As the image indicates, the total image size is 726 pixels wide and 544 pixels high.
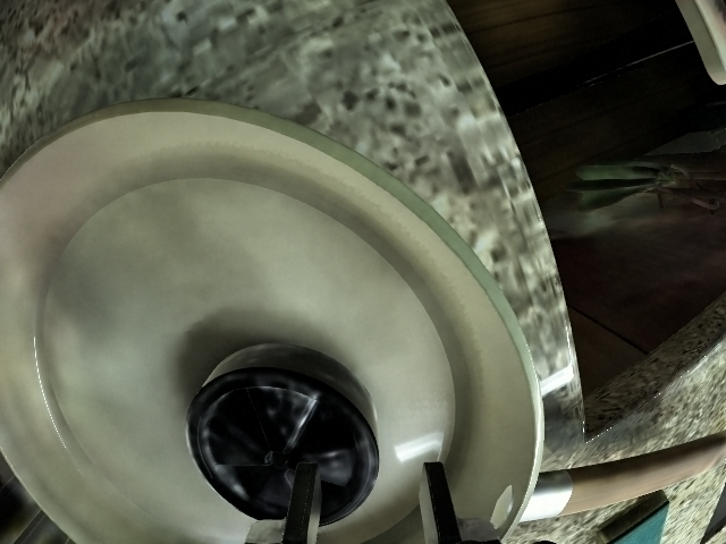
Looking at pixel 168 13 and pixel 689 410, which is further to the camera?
pixel 689 410

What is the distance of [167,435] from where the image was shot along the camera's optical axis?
0.163 m

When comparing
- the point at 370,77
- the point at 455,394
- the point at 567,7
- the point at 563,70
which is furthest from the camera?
the point at 567,7

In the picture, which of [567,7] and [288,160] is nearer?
[288,160]

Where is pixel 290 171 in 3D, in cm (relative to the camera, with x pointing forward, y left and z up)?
(12.5, 2.6, 3.7)

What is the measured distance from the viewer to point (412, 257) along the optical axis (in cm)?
13.5

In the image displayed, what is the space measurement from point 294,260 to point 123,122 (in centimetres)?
8.4

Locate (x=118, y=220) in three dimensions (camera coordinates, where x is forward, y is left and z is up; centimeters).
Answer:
(13.8, 11.4, 2.4)

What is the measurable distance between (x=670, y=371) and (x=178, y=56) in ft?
1.120

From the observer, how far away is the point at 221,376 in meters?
0.131

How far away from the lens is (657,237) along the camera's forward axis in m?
0.392

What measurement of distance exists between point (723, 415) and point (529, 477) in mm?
269

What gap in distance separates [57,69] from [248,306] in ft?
0.584

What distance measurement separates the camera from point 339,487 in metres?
0.148

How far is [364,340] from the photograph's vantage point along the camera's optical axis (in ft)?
0.493

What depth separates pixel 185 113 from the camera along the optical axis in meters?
0.083

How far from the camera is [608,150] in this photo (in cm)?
95.0

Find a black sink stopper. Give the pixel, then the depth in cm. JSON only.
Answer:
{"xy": [250, 411], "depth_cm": 14.2}
